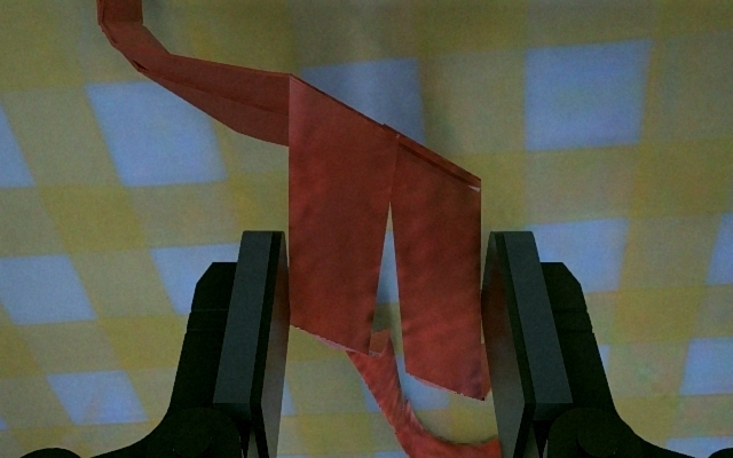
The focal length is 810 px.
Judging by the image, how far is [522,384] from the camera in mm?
113

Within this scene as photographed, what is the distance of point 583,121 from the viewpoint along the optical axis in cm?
20.2

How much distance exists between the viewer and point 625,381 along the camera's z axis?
272 mm

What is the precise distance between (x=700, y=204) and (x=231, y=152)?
12.6 centimetres

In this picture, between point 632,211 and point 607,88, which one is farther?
point 632,211

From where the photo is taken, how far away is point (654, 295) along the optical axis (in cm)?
24.4

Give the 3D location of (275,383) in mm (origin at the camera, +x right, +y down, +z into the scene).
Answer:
(-14, 24, 127)

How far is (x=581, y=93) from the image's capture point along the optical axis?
196 mm

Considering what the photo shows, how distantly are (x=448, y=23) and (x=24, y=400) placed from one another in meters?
0.20

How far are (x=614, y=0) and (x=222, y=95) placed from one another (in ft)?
0.31

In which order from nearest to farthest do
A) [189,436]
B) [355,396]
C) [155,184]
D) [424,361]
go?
1. [189,436]
2. [424,361]
3. [155,184]
4. [355,396]

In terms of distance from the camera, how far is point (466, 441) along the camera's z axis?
0.978 ft

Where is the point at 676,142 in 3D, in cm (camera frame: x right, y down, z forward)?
(7.8, -2.2, 20.5)

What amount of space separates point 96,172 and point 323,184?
10.8 centimetres

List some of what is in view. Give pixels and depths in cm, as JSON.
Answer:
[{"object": "red lanyard", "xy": [332, 172], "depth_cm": 12.9}]

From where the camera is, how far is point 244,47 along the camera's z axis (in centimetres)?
19.0

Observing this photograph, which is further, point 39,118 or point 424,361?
point 39,118

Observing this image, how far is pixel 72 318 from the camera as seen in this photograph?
0.26 meters
